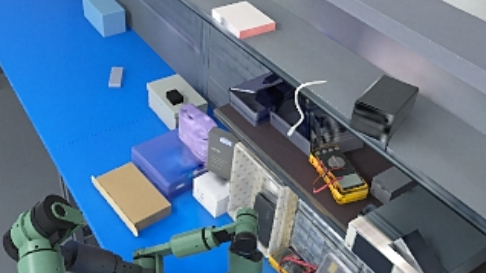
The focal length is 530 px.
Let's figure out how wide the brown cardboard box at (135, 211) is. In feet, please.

~0.6 ft

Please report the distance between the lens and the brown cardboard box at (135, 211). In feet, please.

~6.3 ft

